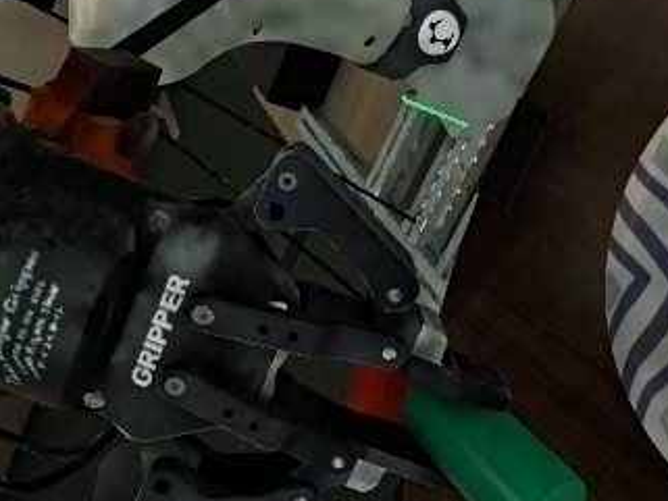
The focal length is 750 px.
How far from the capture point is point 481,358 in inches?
14.09

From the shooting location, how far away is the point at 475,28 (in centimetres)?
62.3

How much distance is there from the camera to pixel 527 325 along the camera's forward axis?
336 millimetres

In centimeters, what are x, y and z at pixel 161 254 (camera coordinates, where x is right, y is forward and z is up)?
(-5.1, 22.7, 0.0)

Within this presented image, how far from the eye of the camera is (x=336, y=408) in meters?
0.265

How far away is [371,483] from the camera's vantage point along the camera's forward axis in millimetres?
255

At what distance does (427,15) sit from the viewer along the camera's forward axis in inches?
23.63

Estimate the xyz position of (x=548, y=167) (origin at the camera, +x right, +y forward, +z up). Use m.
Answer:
(0.101, 0.342, 0.039)

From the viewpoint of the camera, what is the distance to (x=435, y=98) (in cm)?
67.9

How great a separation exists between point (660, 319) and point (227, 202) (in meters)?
0.148

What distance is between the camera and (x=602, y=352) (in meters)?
0.298

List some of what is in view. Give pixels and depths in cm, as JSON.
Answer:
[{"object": "green cylinder", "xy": [500, 489], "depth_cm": 22.2}]
